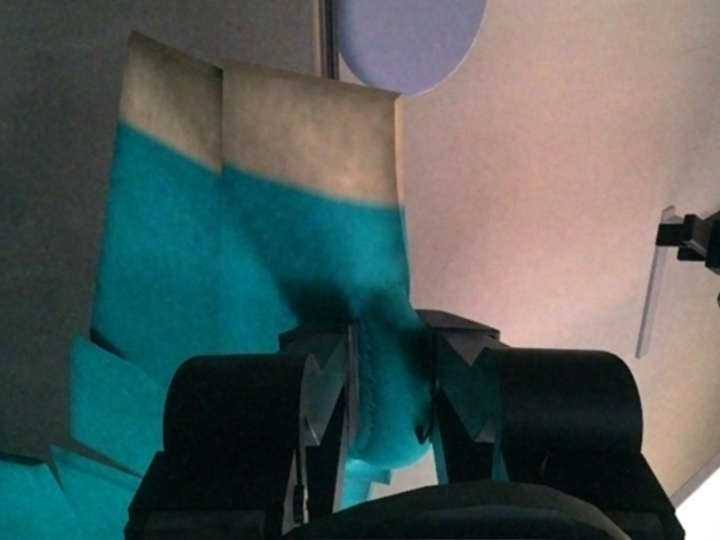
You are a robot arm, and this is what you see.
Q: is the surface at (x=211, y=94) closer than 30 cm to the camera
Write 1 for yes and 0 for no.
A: 1
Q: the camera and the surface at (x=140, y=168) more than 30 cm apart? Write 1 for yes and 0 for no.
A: 0
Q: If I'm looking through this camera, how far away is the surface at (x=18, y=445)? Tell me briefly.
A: The surface at (x=18, y=445) is at a depth of 45.8 cm.
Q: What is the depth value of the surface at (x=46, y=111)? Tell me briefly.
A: The surface at (x=46, y=111) lies at roughly 40.0 cm from the camera.
